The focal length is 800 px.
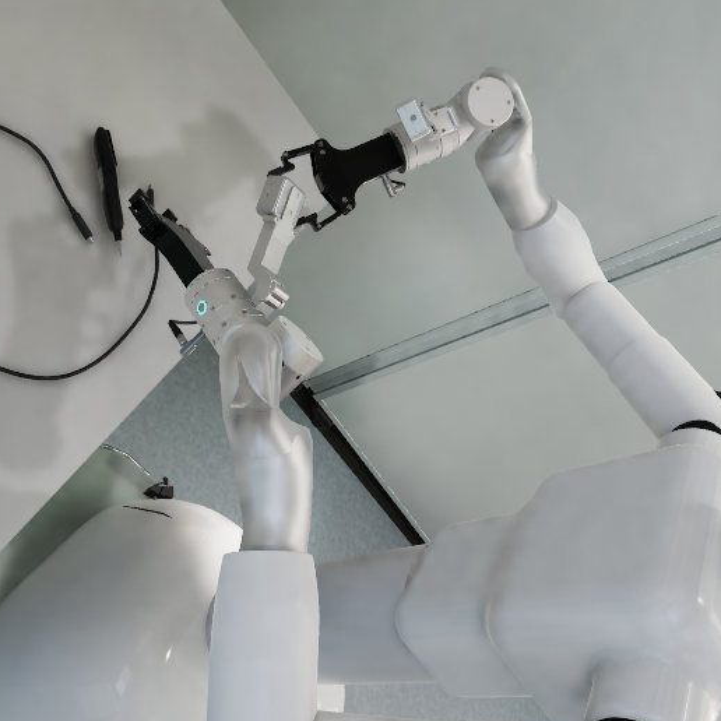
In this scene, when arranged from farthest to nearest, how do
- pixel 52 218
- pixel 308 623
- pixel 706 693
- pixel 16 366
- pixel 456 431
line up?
pixel 456 431, pixel 52 218, pixel 16 366, pixel 706 693, pixel 308 623

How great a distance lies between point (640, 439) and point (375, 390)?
62.1 centimetres

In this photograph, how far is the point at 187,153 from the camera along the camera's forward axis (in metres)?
1.04

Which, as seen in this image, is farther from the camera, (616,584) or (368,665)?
(368,665)

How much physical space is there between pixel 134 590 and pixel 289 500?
65.0 cm

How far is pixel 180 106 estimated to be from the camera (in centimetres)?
105.6

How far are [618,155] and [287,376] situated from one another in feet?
3.04

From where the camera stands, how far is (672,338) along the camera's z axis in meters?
1.55

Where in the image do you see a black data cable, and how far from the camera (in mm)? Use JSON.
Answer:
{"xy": [78, 220], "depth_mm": 875}

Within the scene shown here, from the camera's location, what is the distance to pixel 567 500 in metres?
0.88

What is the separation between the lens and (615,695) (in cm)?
68.0

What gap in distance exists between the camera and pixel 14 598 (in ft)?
4.26

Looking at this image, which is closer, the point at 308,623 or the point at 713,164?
the point at 308,623

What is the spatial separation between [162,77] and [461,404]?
3.531 ft

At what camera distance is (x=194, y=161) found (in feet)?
3.43

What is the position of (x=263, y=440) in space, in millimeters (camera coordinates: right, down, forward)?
(-82, 68, 672)

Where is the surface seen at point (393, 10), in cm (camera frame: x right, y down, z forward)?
(5.7, -61.7, 140.5)

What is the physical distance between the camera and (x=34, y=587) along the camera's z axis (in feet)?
4.27
